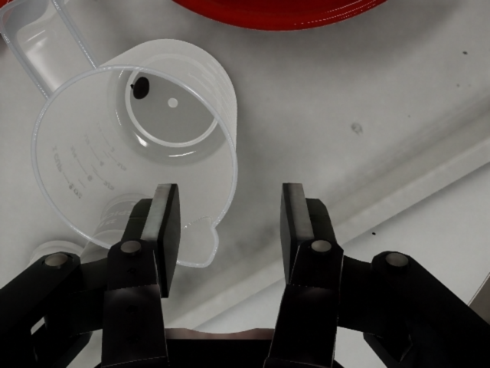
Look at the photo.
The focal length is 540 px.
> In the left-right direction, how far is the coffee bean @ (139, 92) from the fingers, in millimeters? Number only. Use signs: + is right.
-49
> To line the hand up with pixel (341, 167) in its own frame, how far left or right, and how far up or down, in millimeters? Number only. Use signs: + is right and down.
[58, 33]
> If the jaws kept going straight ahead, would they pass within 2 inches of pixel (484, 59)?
No
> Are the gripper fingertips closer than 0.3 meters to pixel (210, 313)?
Yes
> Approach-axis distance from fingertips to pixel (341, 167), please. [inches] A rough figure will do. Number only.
4
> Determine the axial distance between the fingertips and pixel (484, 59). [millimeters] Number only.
101
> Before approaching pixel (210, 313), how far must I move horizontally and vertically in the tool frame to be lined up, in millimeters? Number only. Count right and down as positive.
[-15, 122]
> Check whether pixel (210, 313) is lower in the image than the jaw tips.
Yes
